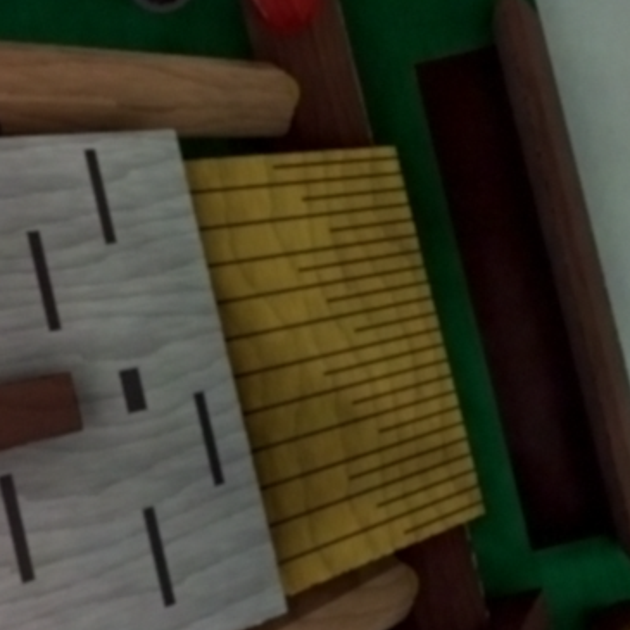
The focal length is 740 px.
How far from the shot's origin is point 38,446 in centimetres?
13.6

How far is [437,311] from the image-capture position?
20.5 cm

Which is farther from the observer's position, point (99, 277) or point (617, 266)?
point (617, 266)

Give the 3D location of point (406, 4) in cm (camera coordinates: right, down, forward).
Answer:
(2.7, -8.8, 20.9)

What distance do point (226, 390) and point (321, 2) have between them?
0.10 meters

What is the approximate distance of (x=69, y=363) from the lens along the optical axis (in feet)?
0.46

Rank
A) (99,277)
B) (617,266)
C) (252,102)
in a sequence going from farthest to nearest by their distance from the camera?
1. (617,266)
2. (252,102)
3. (99,277)

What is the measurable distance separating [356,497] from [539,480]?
0.07 m

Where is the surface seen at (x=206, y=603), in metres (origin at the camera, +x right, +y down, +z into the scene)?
(-0.019, 0.053, 0.141)

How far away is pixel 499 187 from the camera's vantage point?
21.2cm

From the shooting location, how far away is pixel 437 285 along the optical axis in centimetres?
20.5

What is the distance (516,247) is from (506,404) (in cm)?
4.6

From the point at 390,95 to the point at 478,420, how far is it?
94 mm

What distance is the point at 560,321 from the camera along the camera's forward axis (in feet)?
0.68

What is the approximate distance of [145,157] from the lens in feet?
0.49

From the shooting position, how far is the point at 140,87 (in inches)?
6.56

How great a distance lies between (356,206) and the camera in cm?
17.9

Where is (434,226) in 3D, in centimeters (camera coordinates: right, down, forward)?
(3.4, -2.5, 20.6)

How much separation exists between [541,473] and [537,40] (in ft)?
0.40

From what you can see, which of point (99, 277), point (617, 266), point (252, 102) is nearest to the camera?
point (99, 277)

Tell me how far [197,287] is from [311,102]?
0.211ft
